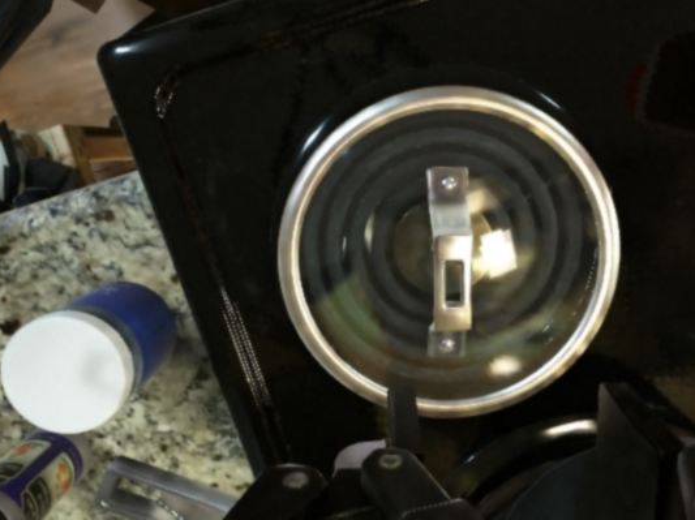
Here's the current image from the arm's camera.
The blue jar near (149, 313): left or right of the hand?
Left!
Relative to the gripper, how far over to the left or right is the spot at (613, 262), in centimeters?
Approximately 8.6 cm right.
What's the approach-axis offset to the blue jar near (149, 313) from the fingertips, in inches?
The blue jar near (149, 313) is 7.7 in ahead.
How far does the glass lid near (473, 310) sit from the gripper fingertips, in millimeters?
Roughly 143 mm.
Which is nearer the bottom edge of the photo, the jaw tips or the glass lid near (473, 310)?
The jaw tips are nearer the bottom of the photo than the glass lid near (473, 310).
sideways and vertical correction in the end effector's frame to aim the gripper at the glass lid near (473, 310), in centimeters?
It's 1.4 cm right and 1.1 cm down in the gripper's frame.
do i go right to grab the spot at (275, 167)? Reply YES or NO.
NO
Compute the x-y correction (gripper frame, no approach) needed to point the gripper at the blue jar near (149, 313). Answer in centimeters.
In the gripper frame, pointing the fingers straight at the blue jar near (149, 313) calls for a shift of 17.4 cm left and 2.7 cm down.
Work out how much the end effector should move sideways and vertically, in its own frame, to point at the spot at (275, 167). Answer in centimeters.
In the end effector's frame, pointing the fingers straight at the spot at (275, 167) calls for a shift of 9.0 cm left and 6.1 cm up.
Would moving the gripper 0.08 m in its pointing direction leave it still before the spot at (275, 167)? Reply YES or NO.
YES
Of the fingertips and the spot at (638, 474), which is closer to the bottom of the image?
The spot at (638, 474) is nearer the bottom of the image than the fingertips.
